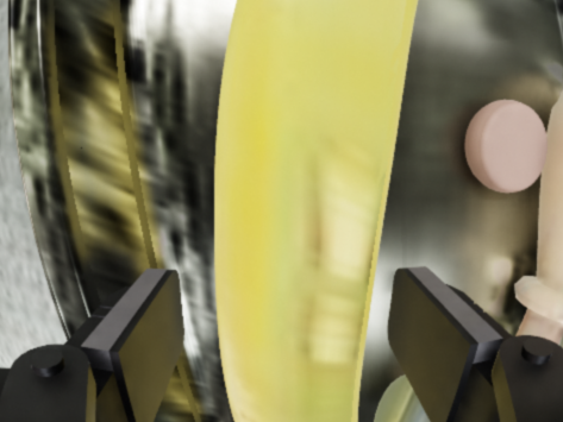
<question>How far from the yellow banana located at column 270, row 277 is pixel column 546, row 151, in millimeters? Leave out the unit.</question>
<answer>81</answer>
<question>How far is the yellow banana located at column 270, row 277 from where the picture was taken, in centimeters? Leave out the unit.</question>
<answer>6.2</answer>
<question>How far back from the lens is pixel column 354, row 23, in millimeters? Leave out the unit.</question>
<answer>51</answer>
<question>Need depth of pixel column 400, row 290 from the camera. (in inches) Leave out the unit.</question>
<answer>3.2</answer>
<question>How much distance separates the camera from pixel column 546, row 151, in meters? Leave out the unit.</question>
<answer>0.081</answer>
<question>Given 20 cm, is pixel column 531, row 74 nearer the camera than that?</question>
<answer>Yes.</answer>
